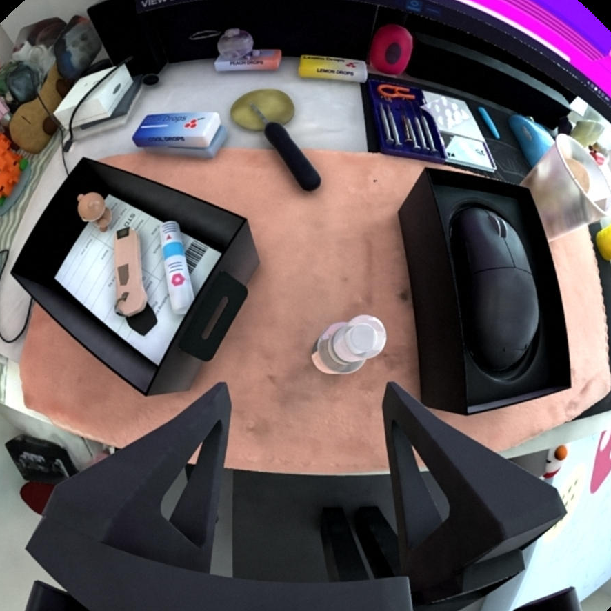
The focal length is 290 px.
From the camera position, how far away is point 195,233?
0.232m

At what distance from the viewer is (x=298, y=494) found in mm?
615

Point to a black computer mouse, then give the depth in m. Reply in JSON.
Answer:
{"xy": [490, 283], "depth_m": 0.161}

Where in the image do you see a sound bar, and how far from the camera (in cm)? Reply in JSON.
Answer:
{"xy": [471, 72], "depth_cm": 26.9}

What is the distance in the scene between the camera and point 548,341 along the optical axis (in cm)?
17.5

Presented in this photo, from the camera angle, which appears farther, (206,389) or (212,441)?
(206,389)

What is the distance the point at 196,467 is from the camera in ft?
0.284

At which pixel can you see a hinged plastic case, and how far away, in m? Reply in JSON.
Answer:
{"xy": [454, 146], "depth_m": 0.268}

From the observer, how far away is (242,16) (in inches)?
9.30

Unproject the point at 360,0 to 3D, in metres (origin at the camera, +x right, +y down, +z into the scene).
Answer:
(0.049, -0.272, 0.153)

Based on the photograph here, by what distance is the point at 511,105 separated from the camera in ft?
0.988

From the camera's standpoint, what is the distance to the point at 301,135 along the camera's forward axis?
0.876ft

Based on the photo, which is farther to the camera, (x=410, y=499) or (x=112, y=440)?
(x=112, y=440)

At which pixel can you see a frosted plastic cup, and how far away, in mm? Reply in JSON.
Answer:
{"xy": [583, 194], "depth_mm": 158}

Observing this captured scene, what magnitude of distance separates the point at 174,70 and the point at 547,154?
1.584 ft

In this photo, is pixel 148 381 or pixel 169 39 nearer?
pixel 148 381

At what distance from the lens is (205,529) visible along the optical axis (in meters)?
0.072

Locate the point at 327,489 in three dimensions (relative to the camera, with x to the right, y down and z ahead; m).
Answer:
(0.056, 0.457, 0.621)

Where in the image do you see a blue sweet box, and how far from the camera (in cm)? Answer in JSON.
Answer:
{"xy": [174, 124], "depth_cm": 22.8}

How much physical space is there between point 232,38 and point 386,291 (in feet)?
1.165

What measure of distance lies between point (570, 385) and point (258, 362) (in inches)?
9.65
